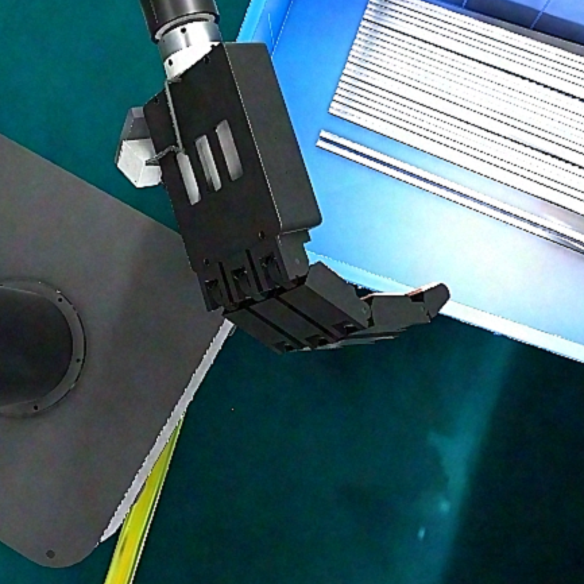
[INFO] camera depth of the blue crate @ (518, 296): 1.098 meters
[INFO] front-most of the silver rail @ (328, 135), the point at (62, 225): the silver rail @ (328, 135)
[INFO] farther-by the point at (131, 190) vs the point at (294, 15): 0.563 meters
